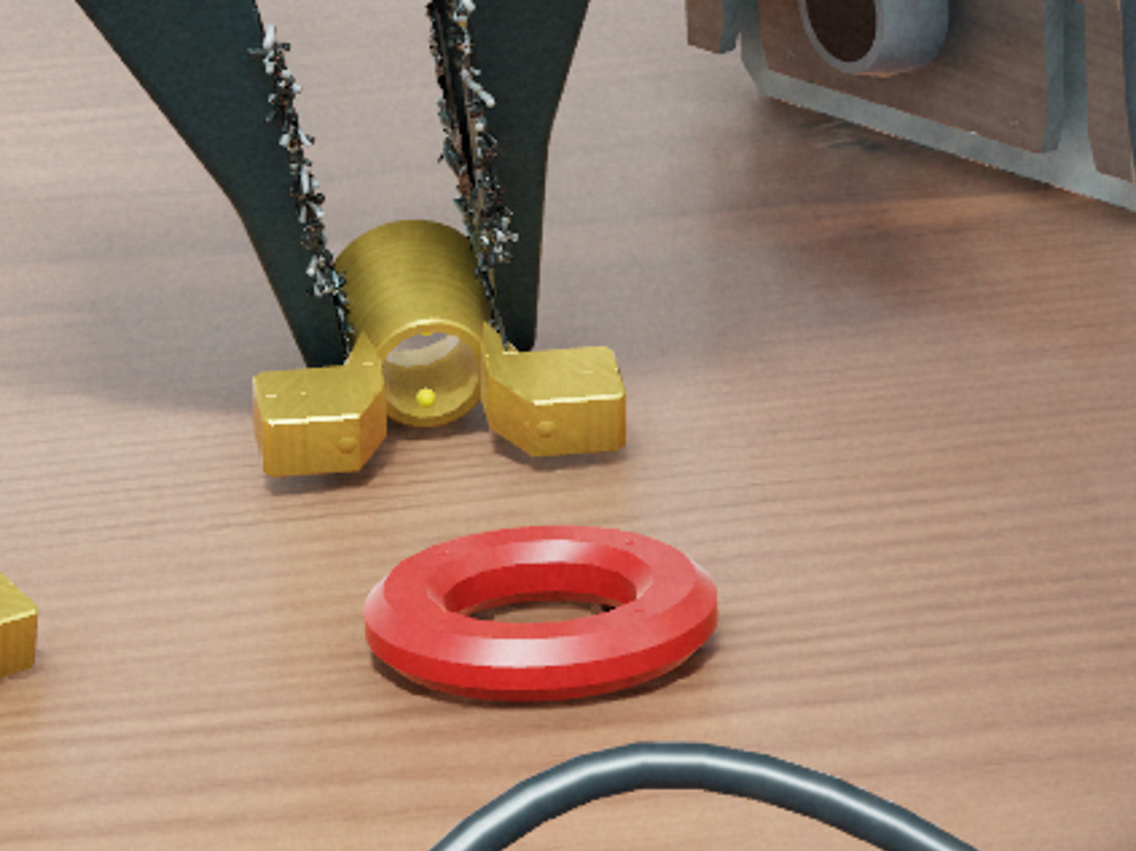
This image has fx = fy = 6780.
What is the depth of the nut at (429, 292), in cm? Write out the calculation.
Real size ~ 2.5 cm
Edge pixels: (424, 220), (440, 426)
Size in pixels = sqrt((440 - 424)**2 + (426 - 220)**2) = 207 px
Depth = focal length * real size / size in pixels = 6780 * 2.5 / 207 = 81.9 cm
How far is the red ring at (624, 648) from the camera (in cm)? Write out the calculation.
Real size ~ 3.8 cm
Edge pixels: (363, 613), (719, 613)
Size in pixels = 719 - 363 = 356 px
Depth = focal length * real size / size in pixels = 6780 * 3.8 / 356 = 72.4 cm
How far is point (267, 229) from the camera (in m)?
0.772
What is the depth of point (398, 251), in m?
0.793
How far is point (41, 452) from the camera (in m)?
0.795
